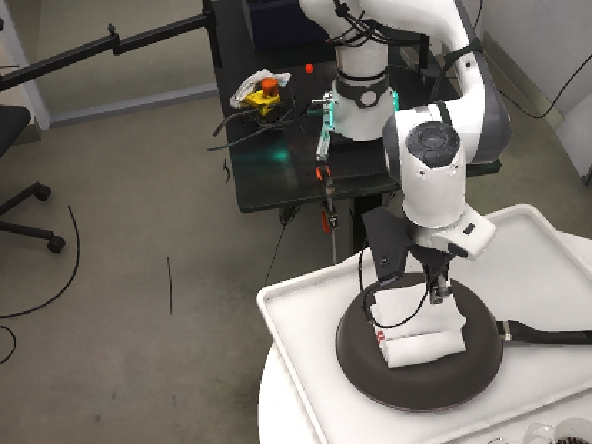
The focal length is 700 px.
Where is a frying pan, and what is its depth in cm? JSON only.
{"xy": [458, 387], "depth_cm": 121.3}
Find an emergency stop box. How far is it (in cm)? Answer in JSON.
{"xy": [269, 93], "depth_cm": 171.5}
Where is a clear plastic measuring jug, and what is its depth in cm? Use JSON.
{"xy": [534, 431], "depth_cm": 112.7}
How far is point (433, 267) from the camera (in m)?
1.073
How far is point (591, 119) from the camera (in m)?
2.574
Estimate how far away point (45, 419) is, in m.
2.167
